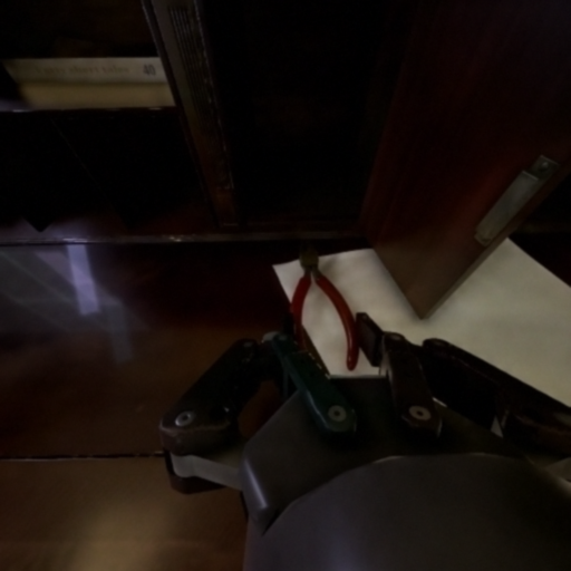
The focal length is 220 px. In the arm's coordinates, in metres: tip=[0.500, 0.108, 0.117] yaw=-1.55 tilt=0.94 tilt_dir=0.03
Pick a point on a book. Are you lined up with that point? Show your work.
Book: pixel (57, 58)
Spot straight below the gripper: (318, 342)
Offset right in the image ≈ -0.281 m
Offset up in the image ≈ 0.271 m
Image right, in the arm's axes = (cos(yaw), sin(yaw)) = (cos(-1.55), sin(-1.55)) = (0.021, -1.000)
Image up, in the arm's axes = (-sin(yaw), cos(yaw)) = (1.000, 0.021)
Move = offset right × image right + offset up × image up = -0.281 × (0.021, -1.000) + 0.271 × (1.000, 0.021) = (0.265, 0.287) m
Goal = tip + move = (0.500, 0.108) + (0.265, 0.287) = (0.765, 0.395) m
Length of the move = √(0.265² + 0.287²) = 0.391 m
Lined up (within 0.02 m)? 0.391 ≥ 0.02, so no
